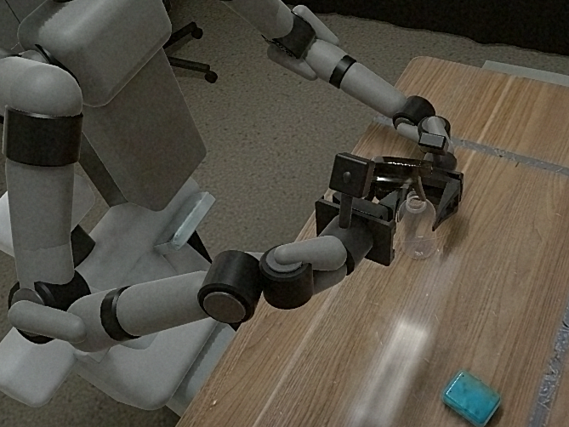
How far back from the lens is the small turquoise block at x=480, y=397?
Around 84.5 cm
Let me know the depth of the clear dispenser bottle at x=421, y=219.
Around 94.9 cm
depth of the surface at x=505, y=160
Around 112.3 cm
Which of the surface at x=252, y=219 and the black spray nozzle at x=391, y=179 is at the greater distance from the camera?
The surface at x=252, y=219
